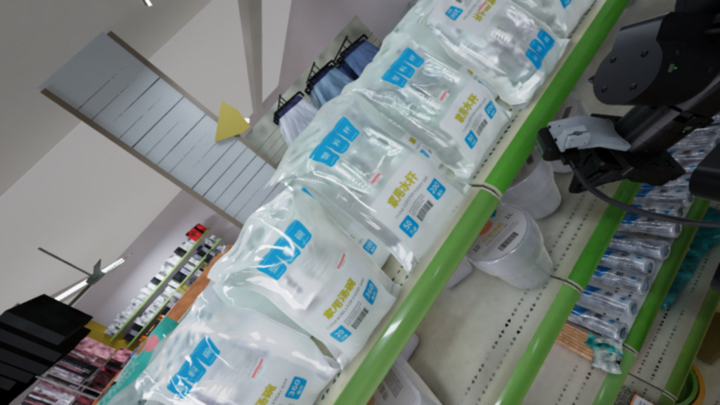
Of pixel column 583, row 143 and the cylindrical plastic pack at column 685, row 197, the camera is closer to pixel column 583, row 143.
The distance from the camera to pixel column 434, row 90 comes out to 42.2 cm.
Along the camera's viewing axis, pixel column 232, row 295 is 46.4 cm out.
From where the picture was taken, pixel column 226, row 359 is about 32.6 cm away.
Measured from the camera, pixel column 500, row 116 is 43.6 cm away.
A string stretched from the cylindrical plastic pack at column 685, row 197 to pixel column 232, row 295 would measure 104.7 cm.
Between pixel column 460, row 39 and pixel column 616, row 144, the one lying at greater depth is pixel column 460, row 39.
